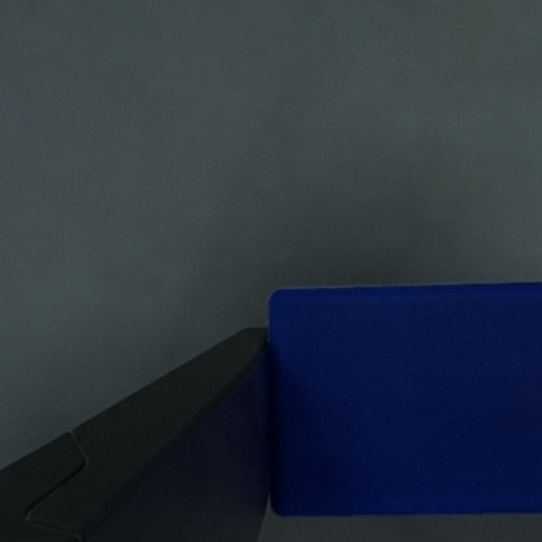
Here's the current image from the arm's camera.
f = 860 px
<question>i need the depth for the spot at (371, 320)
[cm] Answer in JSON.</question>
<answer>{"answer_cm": 10.0}</answer>
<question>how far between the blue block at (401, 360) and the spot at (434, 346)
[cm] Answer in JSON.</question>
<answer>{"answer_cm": 0.4}</answer>
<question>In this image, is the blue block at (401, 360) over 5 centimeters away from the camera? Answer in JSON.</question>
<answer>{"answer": true}</answer>
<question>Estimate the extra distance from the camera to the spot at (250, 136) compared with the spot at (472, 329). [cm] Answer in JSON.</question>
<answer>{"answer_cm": 11.1}</answer>
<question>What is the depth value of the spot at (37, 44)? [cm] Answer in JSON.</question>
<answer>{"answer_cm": 21.9}</answer>
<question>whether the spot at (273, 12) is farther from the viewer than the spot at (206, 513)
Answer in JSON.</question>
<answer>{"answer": true}</answer>
